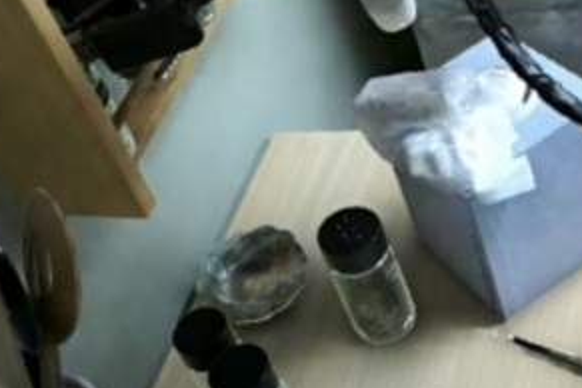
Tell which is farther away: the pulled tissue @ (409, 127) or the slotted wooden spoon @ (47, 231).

the pulled tissue

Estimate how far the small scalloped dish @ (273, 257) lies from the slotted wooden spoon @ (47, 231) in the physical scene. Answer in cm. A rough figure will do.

32 cm

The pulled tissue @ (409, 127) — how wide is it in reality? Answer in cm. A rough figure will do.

9 cm

